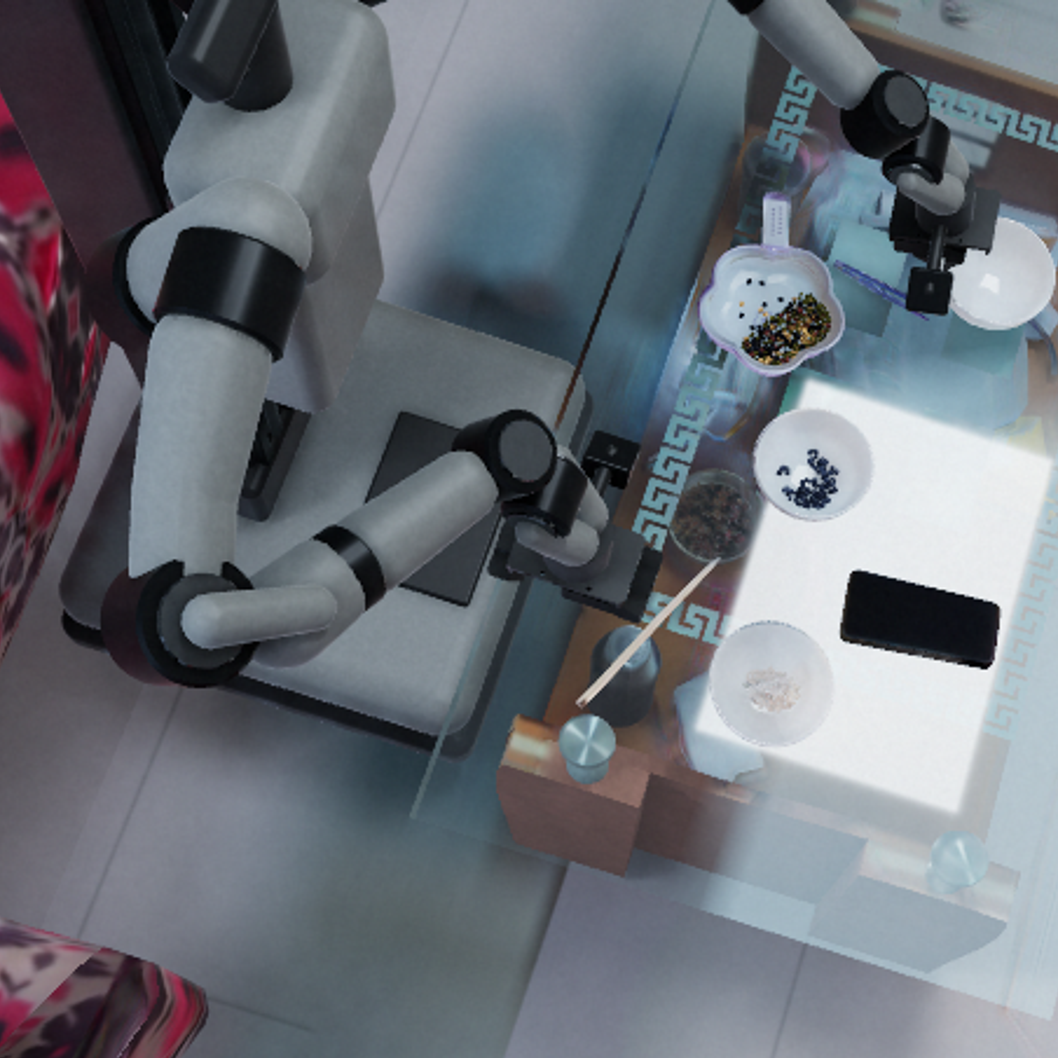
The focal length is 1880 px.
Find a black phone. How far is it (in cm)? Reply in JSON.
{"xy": [890, 602], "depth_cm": 186.8}
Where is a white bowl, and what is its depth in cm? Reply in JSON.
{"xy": [782, 450], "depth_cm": 189.5}
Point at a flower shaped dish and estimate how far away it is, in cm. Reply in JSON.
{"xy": [792, 263], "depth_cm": 196.4}
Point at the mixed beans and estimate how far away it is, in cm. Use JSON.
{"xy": [818, 338], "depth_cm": 194.0}
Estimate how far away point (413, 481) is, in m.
1.356
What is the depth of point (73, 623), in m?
2.117
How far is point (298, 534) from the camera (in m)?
2.087
